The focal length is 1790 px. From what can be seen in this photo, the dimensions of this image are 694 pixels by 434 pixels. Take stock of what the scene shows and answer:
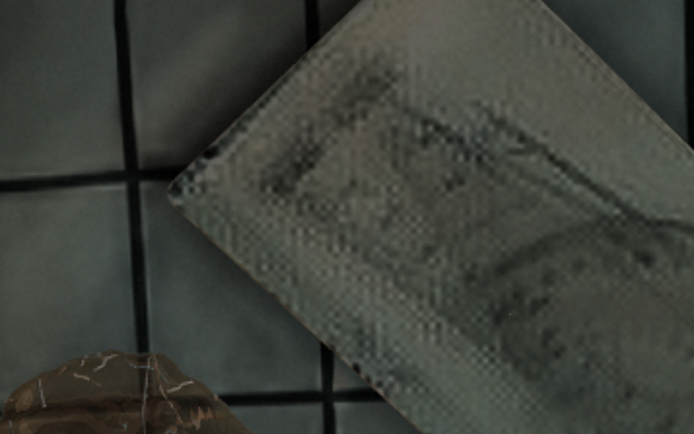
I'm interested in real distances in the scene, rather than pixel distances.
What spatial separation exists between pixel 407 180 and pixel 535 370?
4.6 centimetres

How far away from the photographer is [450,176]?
1.169 feet

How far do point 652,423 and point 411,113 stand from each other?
0.260 feet

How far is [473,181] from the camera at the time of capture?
356 millimetres

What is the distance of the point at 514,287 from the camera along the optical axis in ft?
1.173

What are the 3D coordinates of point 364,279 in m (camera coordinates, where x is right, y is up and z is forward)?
(0.004, -0.013, 0.359)

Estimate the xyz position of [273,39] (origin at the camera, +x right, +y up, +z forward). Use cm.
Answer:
(-1.5, 3.6, 36.6)

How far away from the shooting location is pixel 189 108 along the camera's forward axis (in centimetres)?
36.6

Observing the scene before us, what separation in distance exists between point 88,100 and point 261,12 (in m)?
0.039

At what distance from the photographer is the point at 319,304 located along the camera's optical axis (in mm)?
360

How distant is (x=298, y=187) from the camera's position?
1.176 feet

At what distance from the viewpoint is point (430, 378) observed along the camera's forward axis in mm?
360

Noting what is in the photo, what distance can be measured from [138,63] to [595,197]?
3.77 inches

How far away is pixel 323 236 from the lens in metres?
0.359

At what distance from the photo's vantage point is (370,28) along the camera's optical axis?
1.164ft

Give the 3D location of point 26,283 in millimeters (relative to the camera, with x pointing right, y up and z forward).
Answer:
(-65, -14, 367)

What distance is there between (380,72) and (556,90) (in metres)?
0.035

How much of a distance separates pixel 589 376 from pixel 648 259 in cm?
2.6
